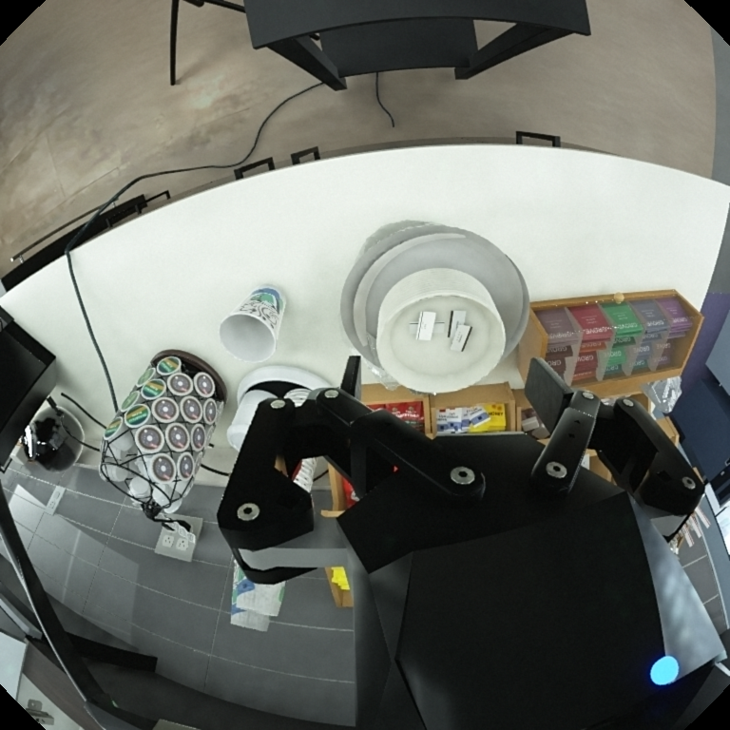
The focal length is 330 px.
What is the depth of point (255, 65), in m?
0.832
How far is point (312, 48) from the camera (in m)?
0.404
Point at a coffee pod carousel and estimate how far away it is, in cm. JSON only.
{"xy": [186, 383], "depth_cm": 55.0}
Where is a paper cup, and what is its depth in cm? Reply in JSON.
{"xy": [258, 314], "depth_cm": 41.5}
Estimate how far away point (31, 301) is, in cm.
51.9
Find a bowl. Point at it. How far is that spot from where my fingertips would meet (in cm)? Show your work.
Where the fingertips would meet: pixel (444, 362), depth ≈ 17.1 cm
Bowl: pixel (413, 363), depth ≈ 41.3 cm
Ahead = object depth - fingertip depth = 41.3 - 17.1 = 24.2 cm
Right of the fingertips ≈ 2.0 cm
Down from the fingertips ≈ -0.1 cm
Straight-line distance = √(ahead² + right² + down²) = √(24.2² + 2.0² + (-0.1)²) = 24.3 cm
